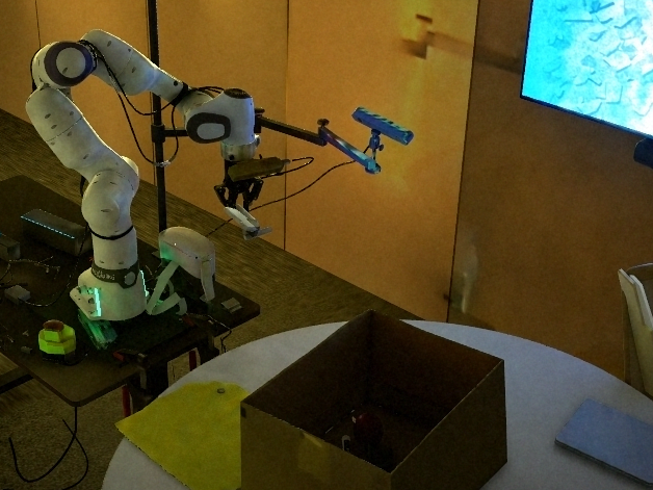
depth reading for the white vr headset at [177, 247] = 2.82 m
straight-line distance the long rectangular box at [50, 229] to the laptop at [595, 429] = 1.64 m
the long rectangular box at [50, 229] z distance from camera = 3.20 m
